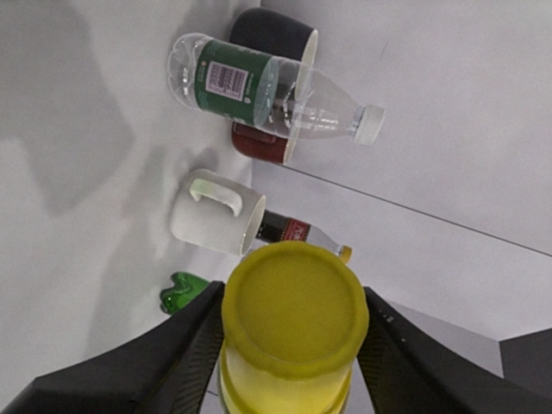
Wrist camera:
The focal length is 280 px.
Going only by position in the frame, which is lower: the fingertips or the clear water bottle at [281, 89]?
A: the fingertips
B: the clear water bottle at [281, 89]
A

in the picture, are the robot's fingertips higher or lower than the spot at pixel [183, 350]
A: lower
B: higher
B

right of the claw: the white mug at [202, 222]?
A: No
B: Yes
A

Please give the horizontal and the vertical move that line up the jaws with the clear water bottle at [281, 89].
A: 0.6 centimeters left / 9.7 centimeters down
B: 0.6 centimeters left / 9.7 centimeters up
B

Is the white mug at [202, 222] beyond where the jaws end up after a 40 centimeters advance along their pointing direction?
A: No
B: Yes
A

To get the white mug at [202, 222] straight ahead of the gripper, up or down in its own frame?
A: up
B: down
B

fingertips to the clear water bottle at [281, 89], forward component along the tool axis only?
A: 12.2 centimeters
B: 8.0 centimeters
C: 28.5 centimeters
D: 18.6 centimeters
A

